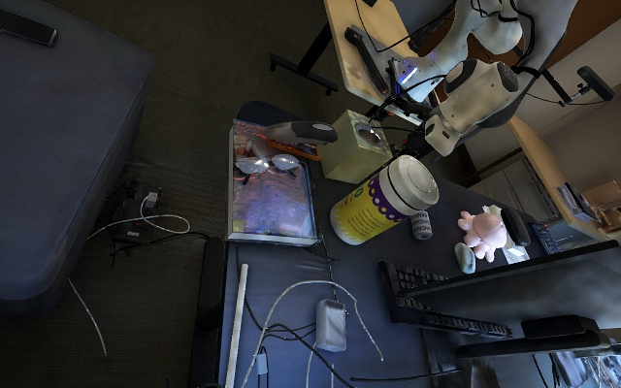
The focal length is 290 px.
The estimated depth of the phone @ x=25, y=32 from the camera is 75.5 centimetres.
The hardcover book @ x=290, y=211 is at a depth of 52.3 centimetres.
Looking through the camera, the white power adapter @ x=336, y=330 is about 47.9 centimetres away.
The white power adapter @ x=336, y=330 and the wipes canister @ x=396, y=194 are 25.3 centimetres apart.
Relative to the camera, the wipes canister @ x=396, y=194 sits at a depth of 50.6 centimetres.
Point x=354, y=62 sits 111.2 centimetres from the camera.
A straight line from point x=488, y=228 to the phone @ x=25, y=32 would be 142.9 centimetres long.
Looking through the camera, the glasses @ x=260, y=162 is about 52.0 centimetres away.
